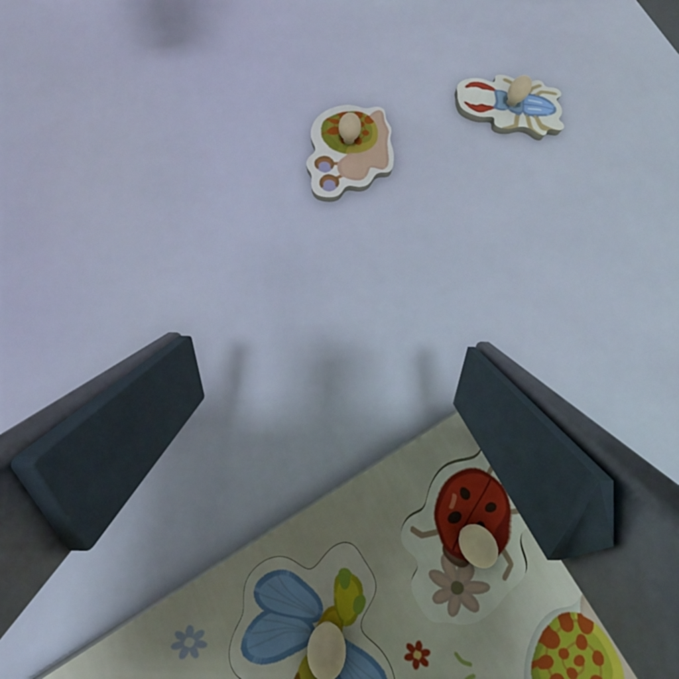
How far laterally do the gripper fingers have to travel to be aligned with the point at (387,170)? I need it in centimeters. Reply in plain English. The side-to-side move that centers the gripper on the point at (387,170) is 3.0 centimeters to the right.
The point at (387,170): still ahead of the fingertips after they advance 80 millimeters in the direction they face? Yes
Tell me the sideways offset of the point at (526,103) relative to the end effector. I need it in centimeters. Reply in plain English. Laterally, the point at (526,103) lies away from the gripper tips by 12.2 centimeters to the right.
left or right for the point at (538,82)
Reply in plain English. With respect to the fingers, the point at (538,82) is located on the right.
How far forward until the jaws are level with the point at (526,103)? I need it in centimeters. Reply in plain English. Measured along the approach axis, the fingertips are short of the point at (526,103) by 14.9 centimeters.
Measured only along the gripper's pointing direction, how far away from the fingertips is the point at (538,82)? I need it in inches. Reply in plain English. For the fingertips to be even with the point at (538,82), the arm must advance 6.4 inches.
